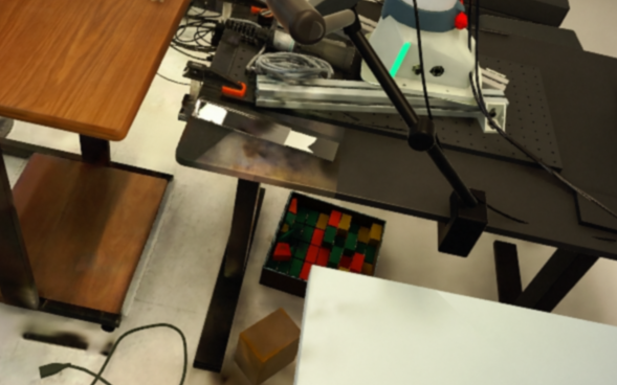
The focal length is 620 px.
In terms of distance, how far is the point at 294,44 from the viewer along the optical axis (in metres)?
1.14

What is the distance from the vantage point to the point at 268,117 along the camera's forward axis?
104.5cm

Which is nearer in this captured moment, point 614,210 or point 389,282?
point 389,282

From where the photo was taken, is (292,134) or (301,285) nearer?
(292,134)

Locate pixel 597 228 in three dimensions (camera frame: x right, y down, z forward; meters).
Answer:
(0.474, 0.059, 1.015)

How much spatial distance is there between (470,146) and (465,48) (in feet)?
0.55

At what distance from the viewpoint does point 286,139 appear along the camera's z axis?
101.5 centimetres

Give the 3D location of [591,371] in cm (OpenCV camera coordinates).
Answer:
(32.4, 20.6, 70.9)

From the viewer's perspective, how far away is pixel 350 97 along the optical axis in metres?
1.06

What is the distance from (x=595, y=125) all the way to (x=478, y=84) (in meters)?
0.31

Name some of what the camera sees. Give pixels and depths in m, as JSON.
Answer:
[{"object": "coiled grey cable", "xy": [289, 69], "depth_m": 1.019}, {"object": "long black angled strip", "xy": [218, 113], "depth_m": 1.023}]

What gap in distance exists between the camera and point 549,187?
1064 millimetres

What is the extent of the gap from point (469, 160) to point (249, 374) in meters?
0.76

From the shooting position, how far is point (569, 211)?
103.2 cm

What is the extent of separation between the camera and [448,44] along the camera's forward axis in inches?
41.02

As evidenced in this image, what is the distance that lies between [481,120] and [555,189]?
0.18m

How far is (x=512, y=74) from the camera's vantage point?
4.123 ft

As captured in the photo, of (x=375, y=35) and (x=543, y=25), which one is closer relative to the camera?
(x=375, y=35)
